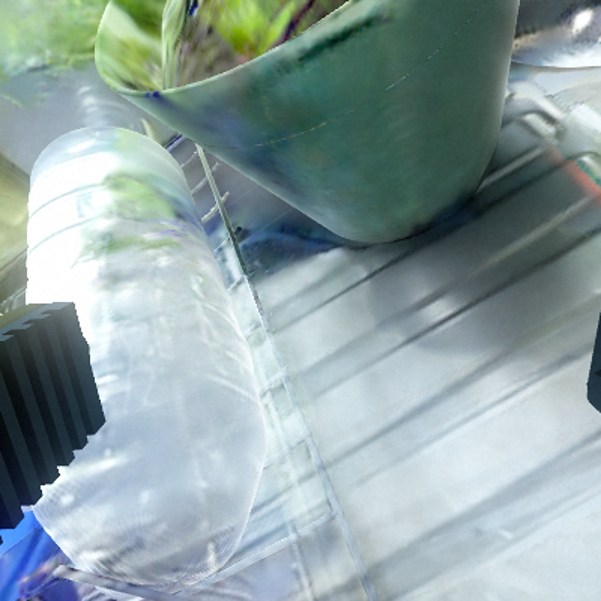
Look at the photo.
Judging by the wrist camera, the tool tip reaches alignment with the point at (277,11) by moving up.
The point at (310,5) is located 3 in from the end effector's fingertips.
Looking down the gripper's axis, the fingertips are behind the point at (277,11) by 2 in.
From the hand's current position, the point at (277,11) is to the left.
